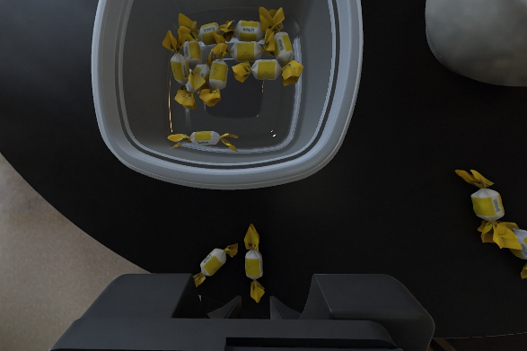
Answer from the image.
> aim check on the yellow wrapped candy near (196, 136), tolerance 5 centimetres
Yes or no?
No
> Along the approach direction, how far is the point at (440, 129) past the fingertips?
I'd say 6.7 centimetres.
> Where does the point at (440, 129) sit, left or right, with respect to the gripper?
Going by the photo, right.
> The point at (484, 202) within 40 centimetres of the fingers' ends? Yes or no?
Yes
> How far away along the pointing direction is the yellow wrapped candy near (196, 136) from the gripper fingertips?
Looks like 6.0 centimetres.
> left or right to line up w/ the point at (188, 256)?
Left.
